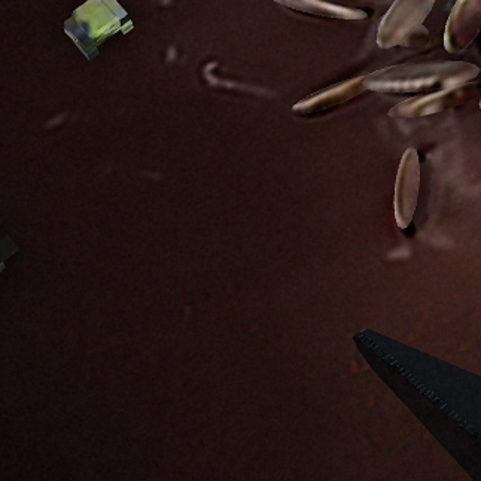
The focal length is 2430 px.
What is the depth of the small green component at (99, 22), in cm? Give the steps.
Actual size ≈ 1.5 cm
Edge pixels: (73, 42), (121, 6)
Size in pixels = √((121 − 73)² + (42 − 6)²) = 60 px
Depth = focal length × actual size / size in pixels = 2430 × 1.5 / 60 = 60.8 cm
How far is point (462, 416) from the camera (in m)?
0.336
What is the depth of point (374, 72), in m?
0.604
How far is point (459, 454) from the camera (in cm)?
34.8
